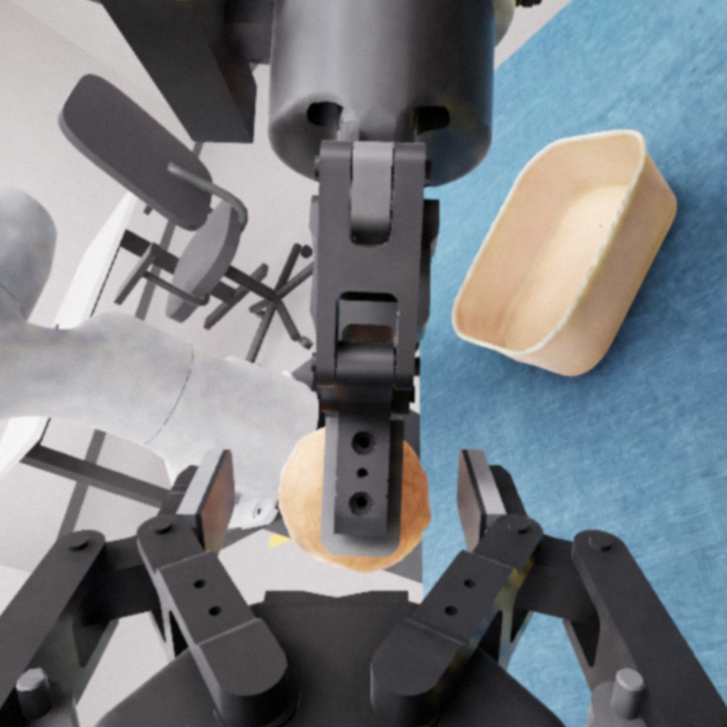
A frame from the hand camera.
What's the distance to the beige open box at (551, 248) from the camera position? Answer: about 50.4cm
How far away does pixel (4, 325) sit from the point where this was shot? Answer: about 50.5cm
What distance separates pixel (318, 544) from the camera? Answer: about 18.8cm
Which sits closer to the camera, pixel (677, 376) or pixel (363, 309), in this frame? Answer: pixel (363, 309)
